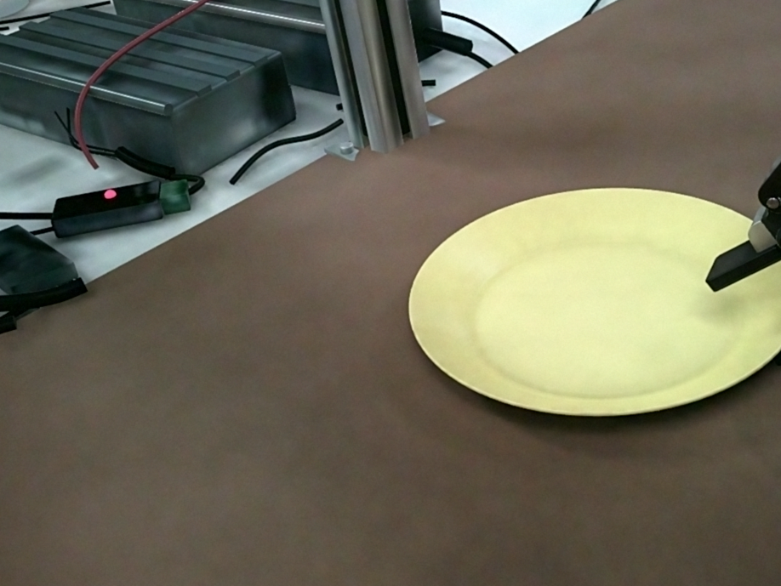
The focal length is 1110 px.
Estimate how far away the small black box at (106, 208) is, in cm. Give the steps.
True size ≈ 8.4 cm
Edge pixels: (51, 219), (188, 194)
Size in the image = √((188 - 51)² + (219 - 194)²) = 139 px
Depth = focal length × true size / size in the image = 1110 × 8.4 / 139 = 67.1 cm
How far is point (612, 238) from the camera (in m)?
0.589
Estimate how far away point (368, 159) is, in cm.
69.8
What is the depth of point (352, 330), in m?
0.559
